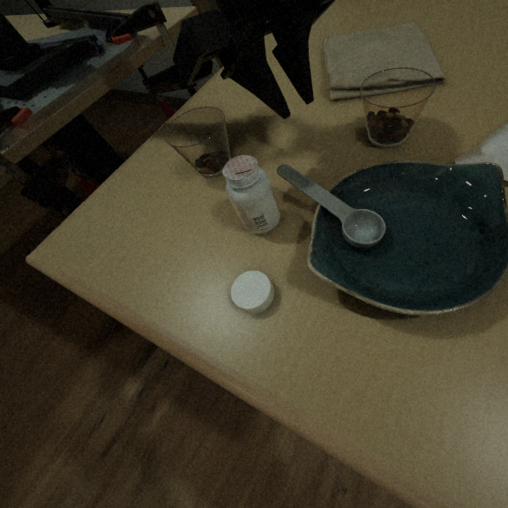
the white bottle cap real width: 43mm
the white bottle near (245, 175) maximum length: 92mm
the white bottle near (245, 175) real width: 49mm
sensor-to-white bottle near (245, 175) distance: 252mm
